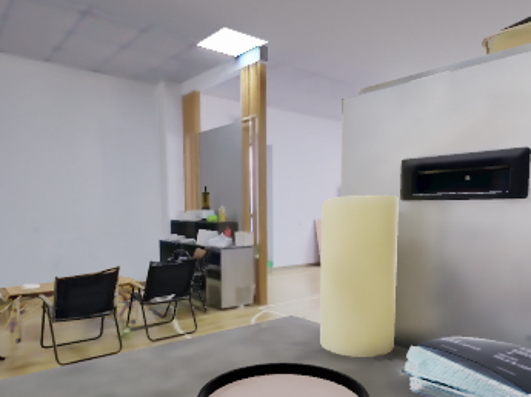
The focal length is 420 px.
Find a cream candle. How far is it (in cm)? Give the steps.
Position in the image: (357, 297)
Edge pixels: (356, 356), (360, 195)
Apparent size = √((360 − 356)² + (356 − 195)²) = 161 px
Real size ≈ 14.6 cm
Depth = focal length × real size / apparent size = 420 × 14.6 / 161 = 38.1 cm
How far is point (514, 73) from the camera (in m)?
0.341
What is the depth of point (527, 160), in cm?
33.6
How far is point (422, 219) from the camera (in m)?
0.414
